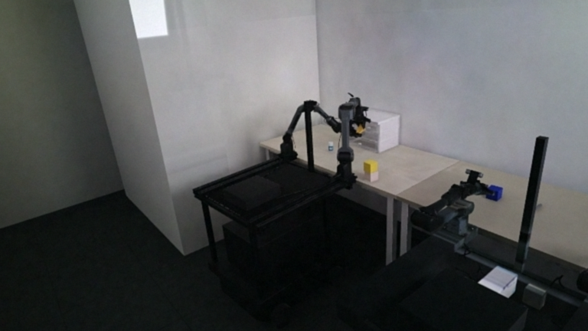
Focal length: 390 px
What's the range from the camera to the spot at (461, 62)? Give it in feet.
7.9 feet

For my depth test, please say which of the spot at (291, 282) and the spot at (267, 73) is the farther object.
the spot at (267, 73)

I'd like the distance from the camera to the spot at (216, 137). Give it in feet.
9.9 feet

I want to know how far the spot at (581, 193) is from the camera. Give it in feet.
6.9 feet

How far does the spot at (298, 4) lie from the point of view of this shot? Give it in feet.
10.4 feet

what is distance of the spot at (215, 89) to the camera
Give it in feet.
9.6 feet

